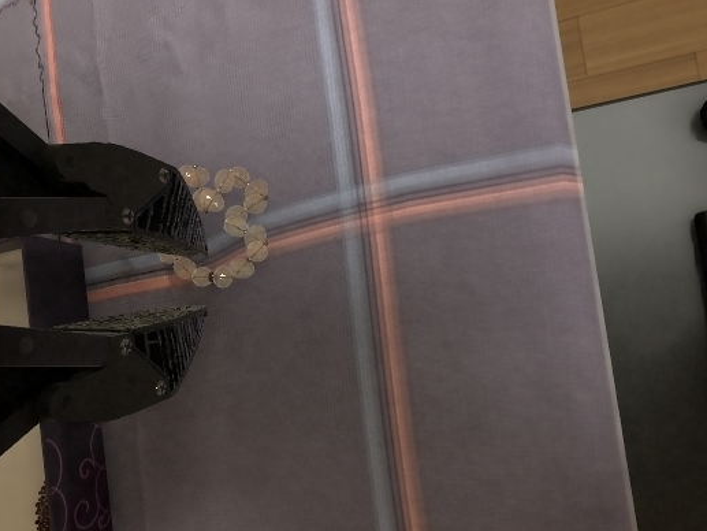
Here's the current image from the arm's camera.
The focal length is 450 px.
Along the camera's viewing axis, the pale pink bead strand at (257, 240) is 201mm out.
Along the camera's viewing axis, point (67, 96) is 243mm out.
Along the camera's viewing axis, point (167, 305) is 222mm out.
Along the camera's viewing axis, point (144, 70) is 230mm out.
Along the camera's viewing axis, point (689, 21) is 836mm out.
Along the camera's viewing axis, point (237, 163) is 214mm out.
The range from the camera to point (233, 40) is 217mm.
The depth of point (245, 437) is 209mm.
